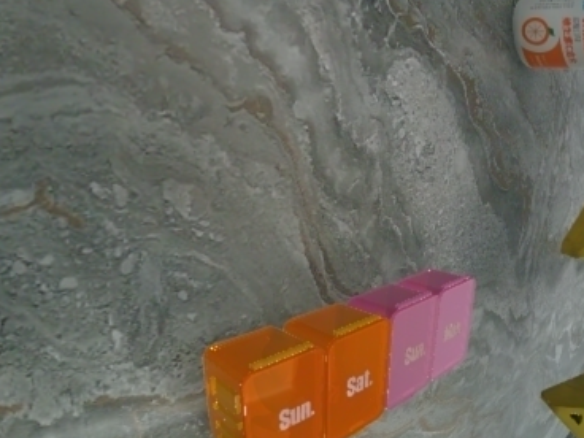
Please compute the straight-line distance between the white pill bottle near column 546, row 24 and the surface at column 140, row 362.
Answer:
approximately 23.8 centimeters
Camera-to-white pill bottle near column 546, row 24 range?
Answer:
approximately 20.1 centimeters
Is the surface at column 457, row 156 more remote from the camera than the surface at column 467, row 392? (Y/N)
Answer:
N
